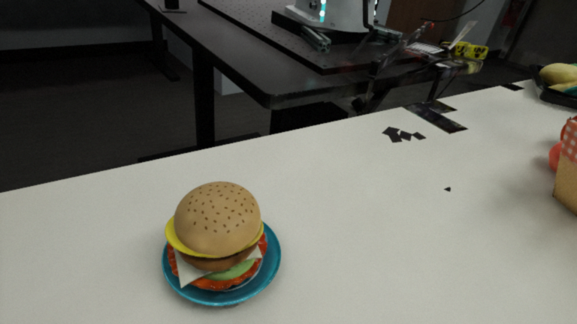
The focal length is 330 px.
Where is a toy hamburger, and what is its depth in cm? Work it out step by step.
Position in the image: (210, 211)
Edges: (188, 248), (246, 189)
Apparent size = sqrt((246 - 188)^2 + (248 - 189)^2) = 83 px
Physical size: about 6.1 cm
Depth = focal length * physical size / apparent size = 330 * 6.1 / 83 = 24.3 cm
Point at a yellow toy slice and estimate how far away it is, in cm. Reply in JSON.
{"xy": [170, 229], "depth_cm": 24.7}
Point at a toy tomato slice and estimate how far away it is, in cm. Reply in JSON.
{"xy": [216, 285], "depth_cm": 24.5}
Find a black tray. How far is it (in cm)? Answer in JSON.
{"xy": [559, 95], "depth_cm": 67.6}
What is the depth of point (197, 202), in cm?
24.3
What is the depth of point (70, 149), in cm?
167.4
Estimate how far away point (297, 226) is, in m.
0.330
